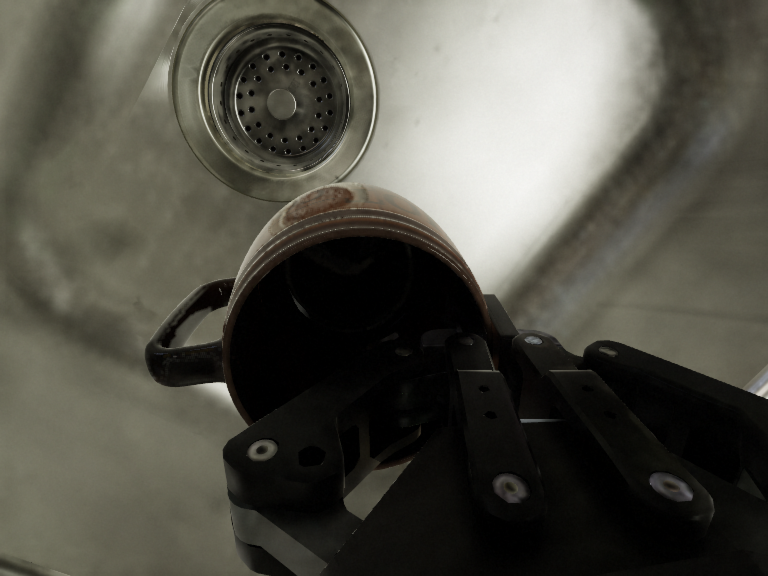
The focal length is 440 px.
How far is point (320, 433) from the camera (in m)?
0.09
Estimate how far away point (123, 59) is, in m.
0.24
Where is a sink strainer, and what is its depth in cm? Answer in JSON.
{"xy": [264, 80], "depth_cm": 28.0}
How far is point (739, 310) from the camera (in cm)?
20.2
